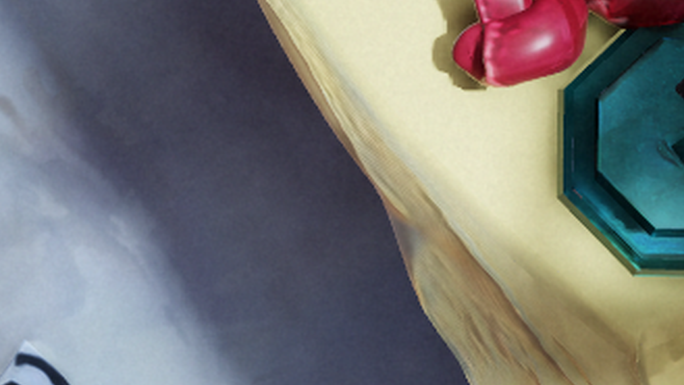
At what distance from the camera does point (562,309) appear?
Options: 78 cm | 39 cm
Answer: 78 cm
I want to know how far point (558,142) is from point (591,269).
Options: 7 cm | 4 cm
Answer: 7 cm
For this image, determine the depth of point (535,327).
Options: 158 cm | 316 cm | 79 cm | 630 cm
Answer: 79 cm
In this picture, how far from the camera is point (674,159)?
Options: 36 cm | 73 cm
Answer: 73 cm
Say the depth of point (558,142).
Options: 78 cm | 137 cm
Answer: 78 cm
